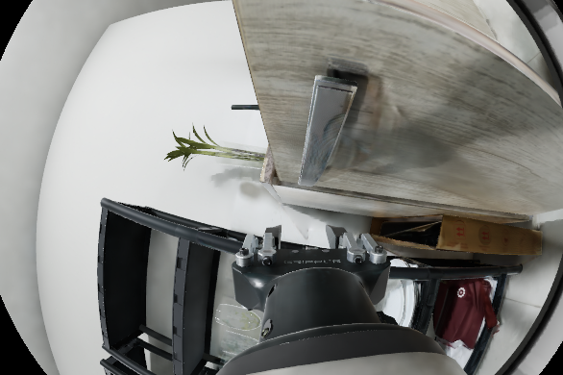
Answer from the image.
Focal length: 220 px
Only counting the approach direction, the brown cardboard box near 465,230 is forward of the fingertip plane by fifteen centimetres.
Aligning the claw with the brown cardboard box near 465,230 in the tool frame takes thirty-nine centimetres right and eight centimetres down.
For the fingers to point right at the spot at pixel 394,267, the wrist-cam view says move down.
